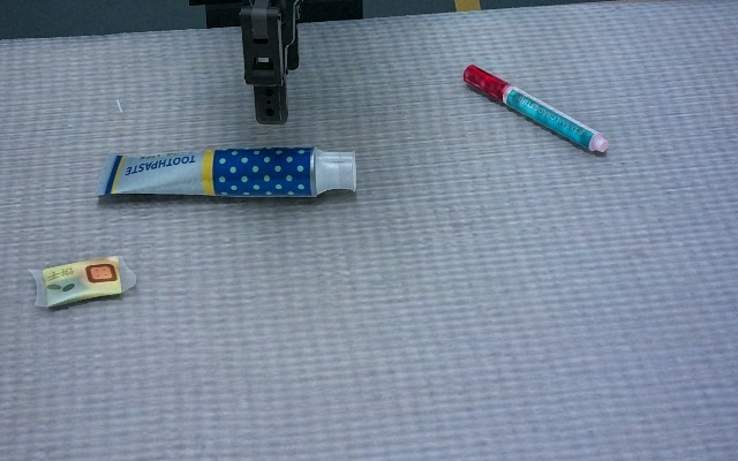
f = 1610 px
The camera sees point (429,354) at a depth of 1.06 meters.
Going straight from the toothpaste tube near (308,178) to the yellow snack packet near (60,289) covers 0.20 meters.
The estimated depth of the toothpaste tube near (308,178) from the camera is 1.18 meters.
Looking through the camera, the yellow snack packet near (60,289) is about 1.10 meters away.
